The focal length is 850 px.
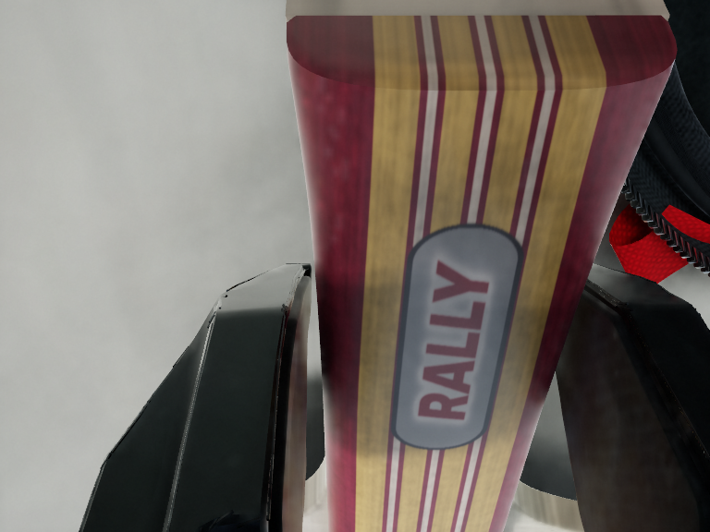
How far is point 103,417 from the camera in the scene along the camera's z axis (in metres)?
0.185

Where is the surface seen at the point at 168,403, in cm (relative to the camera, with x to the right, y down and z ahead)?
(-1.7, 1.2, 7.6)

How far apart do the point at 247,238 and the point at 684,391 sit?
95 mm

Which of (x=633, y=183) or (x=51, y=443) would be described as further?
(x=51, y=443)

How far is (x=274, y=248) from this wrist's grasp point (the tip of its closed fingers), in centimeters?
4.9

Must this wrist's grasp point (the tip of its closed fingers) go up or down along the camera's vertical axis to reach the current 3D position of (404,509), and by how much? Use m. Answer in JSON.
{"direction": "down", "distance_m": 0.030}

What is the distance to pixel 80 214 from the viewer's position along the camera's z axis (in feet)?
0.481

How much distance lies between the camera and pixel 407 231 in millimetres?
70

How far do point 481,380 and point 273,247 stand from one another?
0.072 metres

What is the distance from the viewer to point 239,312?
77 mm

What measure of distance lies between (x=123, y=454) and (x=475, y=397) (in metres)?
0.037

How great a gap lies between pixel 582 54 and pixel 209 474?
0.040m

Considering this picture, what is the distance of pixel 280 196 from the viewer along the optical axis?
0.143 m

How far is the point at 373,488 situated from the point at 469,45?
6.1 centimetres

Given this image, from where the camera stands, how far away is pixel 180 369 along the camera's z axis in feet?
0.265

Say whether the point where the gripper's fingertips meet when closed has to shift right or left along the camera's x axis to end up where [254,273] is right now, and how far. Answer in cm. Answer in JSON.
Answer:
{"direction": "left", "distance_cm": 2.7}

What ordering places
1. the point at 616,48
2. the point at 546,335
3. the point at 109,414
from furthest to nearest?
the point at 109,414
the point at 546,335
the point at 616,48

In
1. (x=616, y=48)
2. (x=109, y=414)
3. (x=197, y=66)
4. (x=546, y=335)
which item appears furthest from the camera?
(x=109, y=414)

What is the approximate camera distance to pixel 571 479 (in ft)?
0.645

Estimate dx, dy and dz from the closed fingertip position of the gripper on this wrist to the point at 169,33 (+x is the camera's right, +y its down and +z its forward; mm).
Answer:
(-36, -35, 15)

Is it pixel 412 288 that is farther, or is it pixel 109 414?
pixel 109 414

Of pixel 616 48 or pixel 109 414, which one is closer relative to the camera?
pixel 616 48

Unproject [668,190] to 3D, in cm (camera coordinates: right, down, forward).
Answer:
(5.0, -1.2, 13.4)

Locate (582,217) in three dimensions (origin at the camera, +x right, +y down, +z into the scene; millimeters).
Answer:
(19, -4, 70)

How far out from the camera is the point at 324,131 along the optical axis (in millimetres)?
64

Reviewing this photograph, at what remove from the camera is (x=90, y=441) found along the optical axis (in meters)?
0.191
